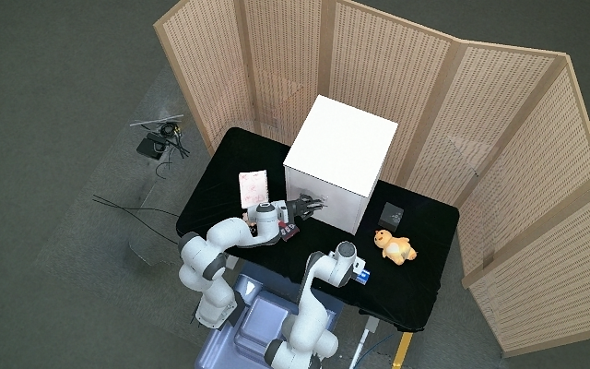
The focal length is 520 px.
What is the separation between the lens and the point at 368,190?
2.222 meters

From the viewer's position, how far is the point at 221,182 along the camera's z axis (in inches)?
113.82

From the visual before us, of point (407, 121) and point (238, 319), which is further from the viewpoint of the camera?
point (238, 319)

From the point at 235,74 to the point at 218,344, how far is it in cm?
151.0

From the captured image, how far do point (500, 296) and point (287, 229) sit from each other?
1.280 meters

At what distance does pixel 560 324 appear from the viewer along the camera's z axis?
7.921 ft

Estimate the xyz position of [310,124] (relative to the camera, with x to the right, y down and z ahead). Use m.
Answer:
(0.070, -0.277, 2.361)

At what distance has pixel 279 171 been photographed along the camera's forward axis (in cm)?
291.5

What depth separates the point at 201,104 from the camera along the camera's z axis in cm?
277.1

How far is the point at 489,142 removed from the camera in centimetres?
269.0

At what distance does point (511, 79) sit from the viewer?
221.7 cm

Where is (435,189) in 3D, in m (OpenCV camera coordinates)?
(0.900, 0.032, 3.301)

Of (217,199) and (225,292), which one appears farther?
(217,199)

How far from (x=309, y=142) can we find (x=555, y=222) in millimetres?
1098

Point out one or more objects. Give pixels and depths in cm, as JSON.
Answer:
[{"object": "white cabinet", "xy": [331, 160], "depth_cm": 228.3}, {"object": "white spiral sketchbook", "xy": [257, 183], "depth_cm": 287.6}, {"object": "yellow plush toy", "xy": [398, 246], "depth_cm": 262.0}, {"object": "dark grey box", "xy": [389, 221], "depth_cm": 268.9}]

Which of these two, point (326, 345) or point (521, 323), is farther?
point (521, 323)

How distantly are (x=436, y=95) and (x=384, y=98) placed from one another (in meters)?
0.292

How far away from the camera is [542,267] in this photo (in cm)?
239.2
